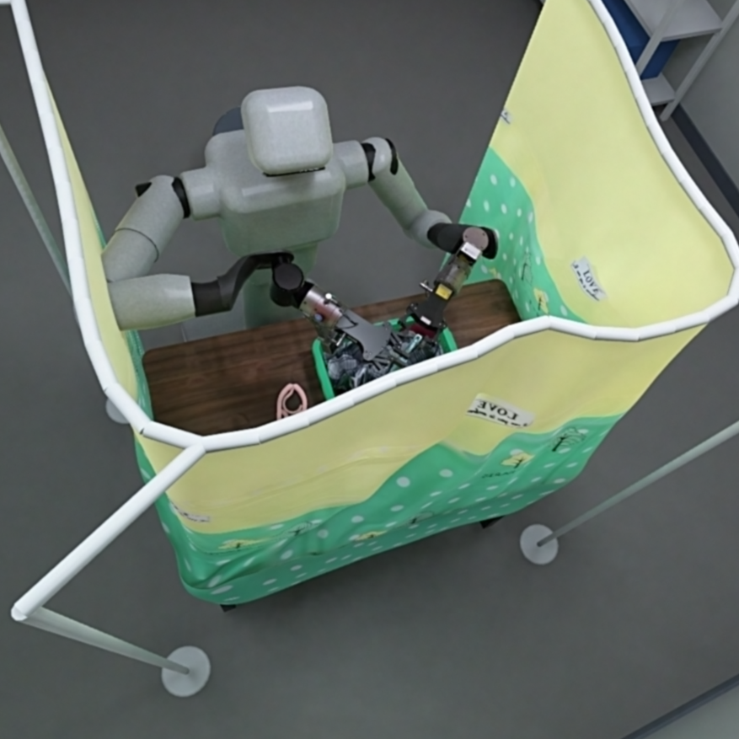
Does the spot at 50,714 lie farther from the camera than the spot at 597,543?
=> no
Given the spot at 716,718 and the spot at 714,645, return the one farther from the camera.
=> the spot at 714,645
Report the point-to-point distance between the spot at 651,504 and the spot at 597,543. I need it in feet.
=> approx. 0.9 ft
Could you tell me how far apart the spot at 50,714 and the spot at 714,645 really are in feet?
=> approx. 7.0 ft
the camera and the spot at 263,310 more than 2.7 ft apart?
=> yes
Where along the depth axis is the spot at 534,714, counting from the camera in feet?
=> approx. 7.4 ft
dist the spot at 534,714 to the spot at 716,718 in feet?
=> approx. 1.8 ft
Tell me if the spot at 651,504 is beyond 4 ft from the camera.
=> yes
